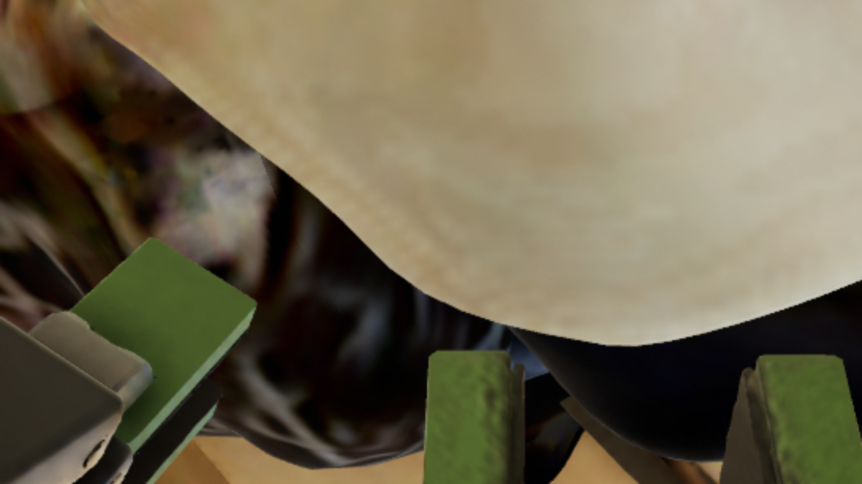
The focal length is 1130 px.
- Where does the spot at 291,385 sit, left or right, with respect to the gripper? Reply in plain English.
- Relative to my fingers, the spot at 291,385 is on my left.
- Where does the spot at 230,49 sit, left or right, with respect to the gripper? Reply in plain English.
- Relative to my fingers, the spot at 230,49 is on my left.
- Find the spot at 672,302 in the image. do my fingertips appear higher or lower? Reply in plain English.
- In the image, the fingertips appear lower than the spot at 672,302.
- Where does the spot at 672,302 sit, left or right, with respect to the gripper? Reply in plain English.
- Relative to my fingers, the spot at 672,302 is on my right.
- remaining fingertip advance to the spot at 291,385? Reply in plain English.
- In the gripper's forward direction, the gap from the tips to the spot at 291,385 measures 14.8 centimeters.
